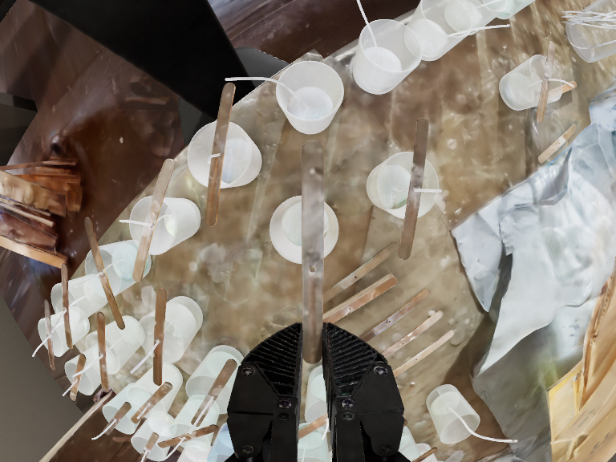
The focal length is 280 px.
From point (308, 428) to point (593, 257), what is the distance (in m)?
0.363

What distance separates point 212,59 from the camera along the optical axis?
44.3cm

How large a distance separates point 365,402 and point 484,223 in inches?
11.13

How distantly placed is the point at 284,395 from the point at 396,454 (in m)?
0.045

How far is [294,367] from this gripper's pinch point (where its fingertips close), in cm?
4.6

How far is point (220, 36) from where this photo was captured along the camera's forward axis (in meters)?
0.392

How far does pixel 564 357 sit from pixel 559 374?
0.068 metres

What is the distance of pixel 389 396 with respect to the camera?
90 mm

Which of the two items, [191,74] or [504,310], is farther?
[191,74]

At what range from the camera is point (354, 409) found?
3.33 inches

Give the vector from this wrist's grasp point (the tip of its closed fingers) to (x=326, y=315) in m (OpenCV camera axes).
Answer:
(0.017, 0.030, 0.149)

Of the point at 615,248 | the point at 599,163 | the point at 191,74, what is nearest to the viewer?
the point at 615,248

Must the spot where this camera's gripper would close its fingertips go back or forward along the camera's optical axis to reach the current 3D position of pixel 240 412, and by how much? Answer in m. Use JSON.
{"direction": "back", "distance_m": 0.072}

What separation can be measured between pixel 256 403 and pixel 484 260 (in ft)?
1.015

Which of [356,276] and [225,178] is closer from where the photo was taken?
[225,178]

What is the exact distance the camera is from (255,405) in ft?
0.283

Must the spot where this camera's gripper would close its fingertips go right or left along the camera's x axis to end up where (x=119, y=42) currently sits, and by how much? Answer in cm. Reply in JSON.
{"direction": "left", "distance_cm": 24.6}

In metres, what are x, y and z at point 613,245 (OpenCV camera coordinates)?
(0.340, 0.016, 0.184)

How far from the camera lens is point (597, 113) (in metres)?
0.253

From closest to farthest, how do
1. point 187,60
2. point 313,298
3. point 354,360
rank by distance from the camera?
point 354,360
point 313,298
point 187,60

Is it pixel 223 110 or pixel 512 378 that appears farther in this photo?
pixel 512 378

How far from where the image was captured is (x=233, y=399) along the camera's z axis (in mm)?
89

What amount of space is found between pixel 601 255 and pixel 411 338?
25.0 cm

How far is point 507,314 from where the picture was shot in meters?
0.242

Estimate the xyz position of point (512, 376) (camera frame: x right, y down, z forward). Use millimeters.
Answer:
(296, 210, 299)

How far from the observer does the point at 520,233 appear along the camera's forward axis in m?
0.276

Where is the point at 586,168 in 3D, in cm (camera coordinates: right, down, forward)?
(39.4, -8.8, 25.8)
